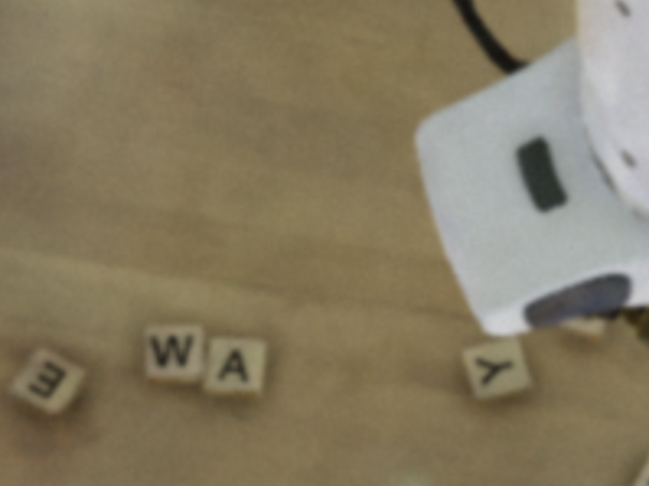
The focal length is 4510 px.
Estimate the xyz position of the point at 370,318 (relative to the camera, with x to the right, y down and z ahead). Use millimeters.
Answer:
(15, 25, 1498)

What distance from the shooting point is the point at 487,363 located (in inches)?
58.36

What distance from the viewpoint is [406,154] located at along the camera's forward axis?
152.3 centimetres

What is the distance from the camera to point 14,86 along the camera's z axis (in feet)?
5.069

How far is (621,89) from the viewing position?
1158 mm

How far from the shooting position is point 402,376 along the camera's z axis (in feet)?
4.883

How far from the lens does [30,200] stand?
152.6 cm

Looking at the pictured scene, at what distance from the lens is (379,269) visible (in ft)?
4.940

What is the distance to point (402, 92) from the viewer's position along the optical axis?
5.031ft

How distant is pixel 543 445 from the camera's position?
4.836ft

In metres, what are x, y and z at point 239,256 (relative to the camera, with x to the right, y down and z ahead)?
(-0.028, 0.004, 1.511)
